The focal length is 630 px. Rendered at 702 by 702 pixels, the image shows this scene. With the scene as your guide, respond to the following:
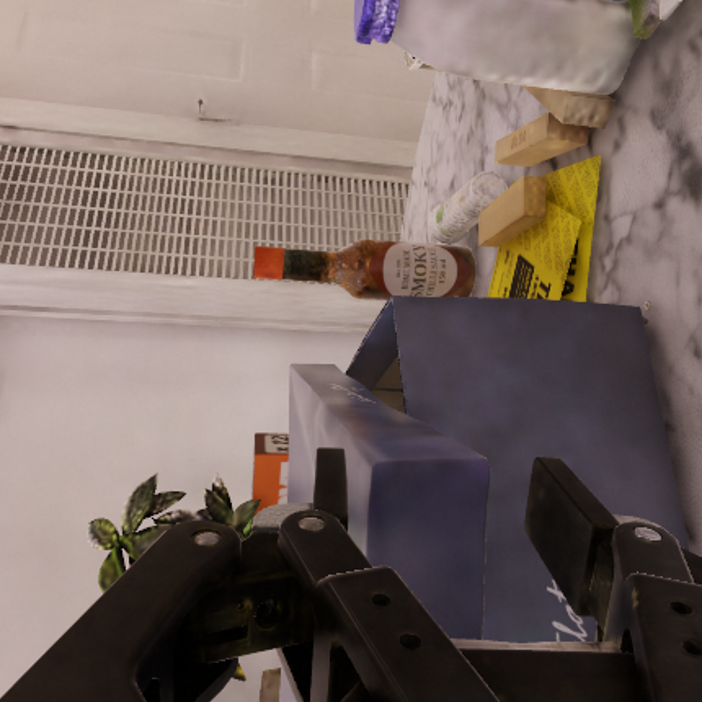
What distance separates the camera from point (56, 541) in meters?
1.217

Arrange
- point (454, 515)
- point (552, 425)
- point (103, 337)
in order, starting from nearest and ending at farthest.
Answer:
point (454, 515), point (552, 425), point (103, 337)

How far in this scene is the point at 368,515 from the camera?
0.161 meters

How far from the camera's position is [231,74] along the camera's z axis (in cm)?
186.9

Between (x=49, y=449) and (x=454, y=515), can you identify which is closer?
(x=454, y=515)

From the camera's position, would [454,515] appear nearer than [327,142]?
Yes

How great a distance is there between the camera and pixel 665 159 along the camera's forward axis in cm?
28.6

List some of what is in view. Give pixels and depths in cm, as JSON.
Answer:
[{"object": "yellow package", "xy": [542, 276], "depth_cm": 38.7}, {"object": "small white container", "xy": [475, 199], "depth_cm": 45.2}, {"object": "brown sauce bottle", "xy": [407, 265], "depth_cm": 50.2}]

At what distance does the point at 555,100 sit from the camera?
33.8 cm

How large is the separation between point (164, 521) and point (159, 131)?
1.181m

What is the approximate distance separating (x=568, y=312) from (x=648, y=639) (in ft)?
0.700

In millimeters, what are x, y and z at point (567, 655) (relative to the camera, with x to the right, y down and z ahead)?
(31, 44, 91)

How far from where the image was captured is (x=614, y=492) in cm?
25.5

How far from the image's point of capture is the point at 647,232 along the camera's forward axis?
0.975 feet

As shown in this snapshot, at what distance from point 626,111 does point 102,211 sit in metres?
1.320

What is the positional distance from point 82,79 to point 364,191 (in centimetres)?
86.9

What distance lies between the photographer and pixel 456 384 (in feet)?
0.839

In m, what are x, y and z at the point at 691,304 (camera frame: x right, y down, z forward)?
(0.144, -0.020, 0.266)
